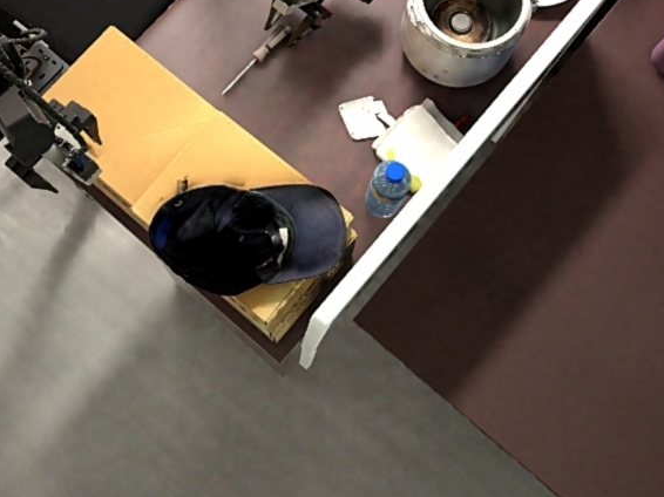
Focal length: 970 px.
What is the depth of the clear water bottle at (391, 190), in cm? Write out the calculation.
Physical span ≈ 6.2 cm
Endpoints: (370, 180), (404, 197)
Apparent span = √((404 - 370)² + (197 - 180)²) = 38 px
Depth = focal length · physical span / apparent span = 970 · 6.2 / 38 = 158.3 cm
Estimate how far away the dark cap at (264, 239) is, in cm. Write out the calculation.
Physical span ≈ 29.6 cm
Endpoints: (149, 236), (346, 242)
Apparent span = √((346 - 149)² + (242 - 236)²) = 197 px
Depth = focal length · physical span / apparent span = 970 · 29.6 / 197 = 145.7 cm
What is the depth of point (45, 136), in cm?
126.2
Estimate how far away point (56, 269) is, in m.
2.455
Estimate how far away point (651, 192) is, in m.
1.746
